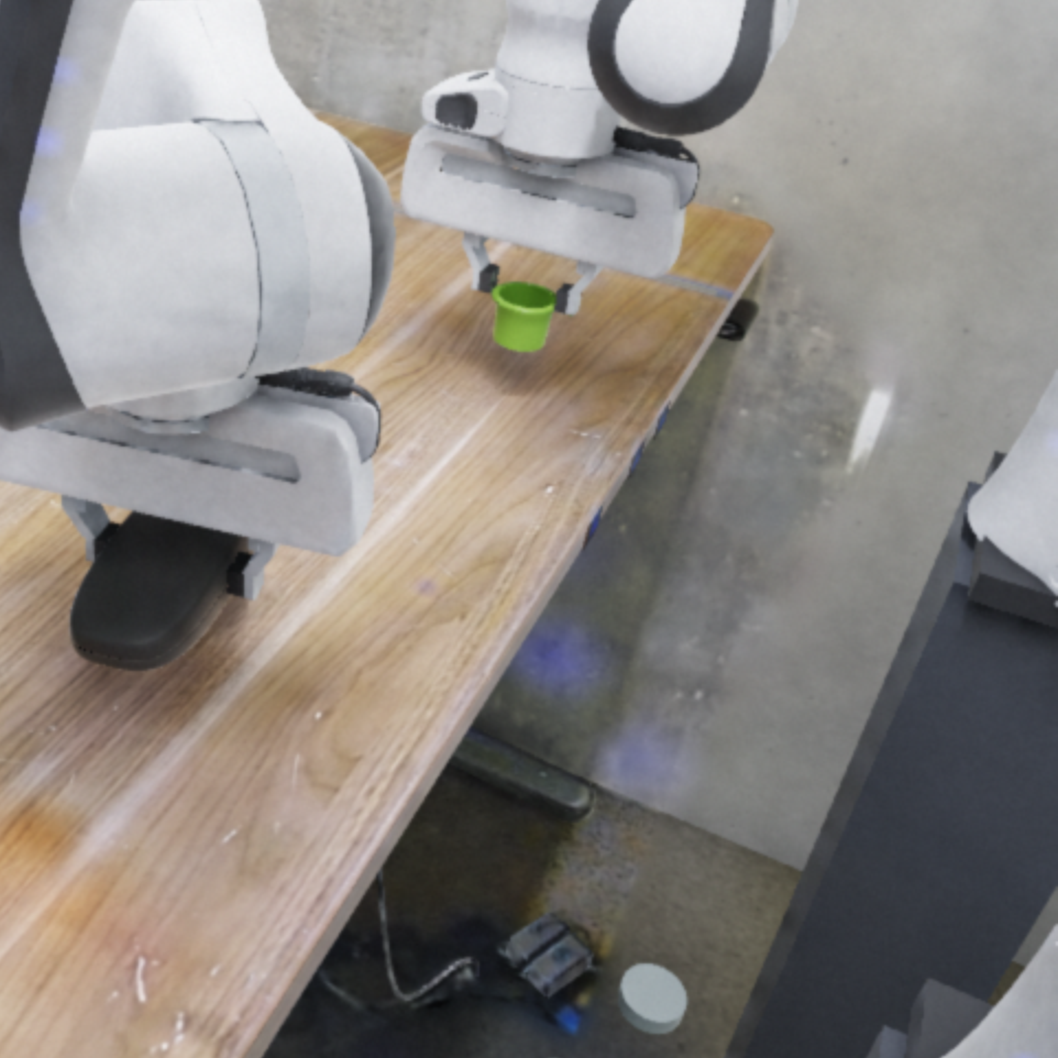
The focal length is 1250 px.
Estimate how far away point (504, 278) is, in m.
1.146
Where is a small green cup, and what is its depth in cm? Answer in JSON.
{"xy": [520, 324], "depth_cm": 91.3}
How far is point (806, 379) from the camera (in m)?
1.388
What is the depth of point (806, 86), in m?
1.251
